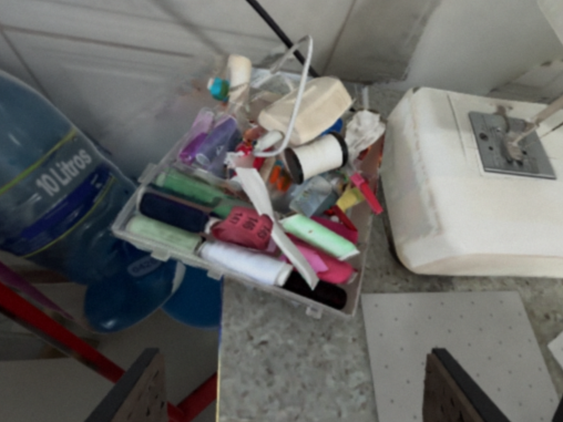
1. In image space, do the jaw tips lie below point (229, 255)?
Yes.
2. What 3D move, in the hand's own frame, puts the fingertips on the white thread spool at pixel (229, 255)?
Move the gripper 4.1 centimeters to the left, 0.6 centimeters up and 10.5 centimeters forward.
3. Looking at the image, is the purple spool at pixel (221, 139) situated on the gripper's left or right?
Left, no doubt.
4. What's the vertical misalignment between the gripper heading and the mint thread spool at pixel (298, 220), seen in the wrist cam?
Offset is 2.8 centimeters up.
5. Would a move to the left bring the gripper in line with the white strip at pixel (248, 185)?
yes
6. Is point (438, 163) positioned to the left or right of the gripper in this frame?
Right.
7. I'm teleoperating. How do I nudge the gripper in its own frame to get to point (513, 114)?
Measured from the fingertips in the gripper's own frame, point (513, 114) lies 20.3 centimeters to the right, 10.9 centimeters up and 19.5 centimeters forward.
